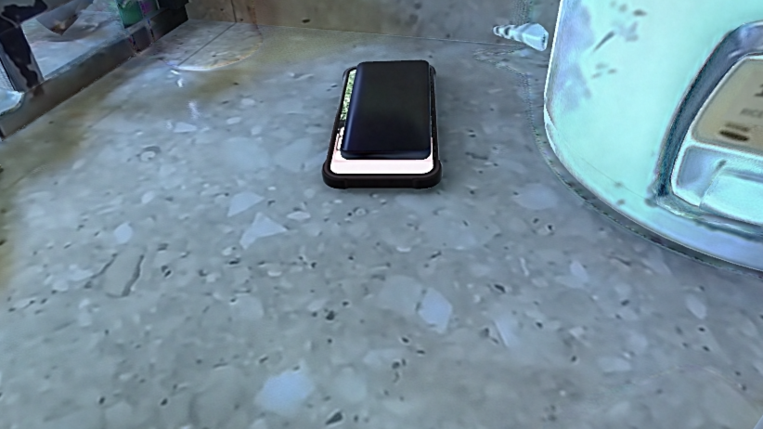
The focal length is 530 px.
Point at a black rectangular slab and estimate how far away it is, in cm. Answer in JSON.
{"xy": [387, 109], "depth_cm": 41.3}
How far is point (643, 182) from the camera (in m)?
0.279
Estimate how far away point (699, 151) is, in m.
0.241
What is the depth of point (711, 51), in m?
0.227
